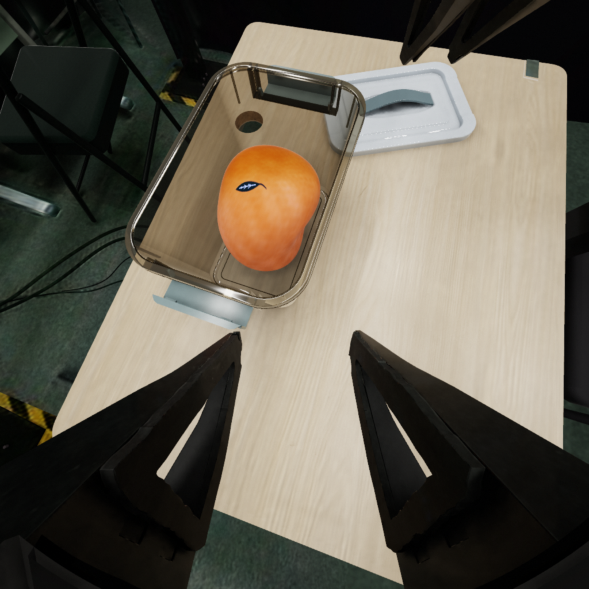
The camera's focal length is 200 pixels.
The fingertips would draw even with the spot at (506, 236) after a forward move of 8.7 in.
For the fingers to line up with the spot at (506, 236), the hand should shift 11.9 in right.
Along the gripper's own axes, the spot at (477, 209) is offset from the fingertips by 10.7 in right, 0.9 in up and 9.9 in forward.
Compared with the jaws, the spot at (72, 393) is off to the left.
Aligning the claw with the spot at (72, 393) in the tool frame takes 11.6 in left and 7.0 in down.
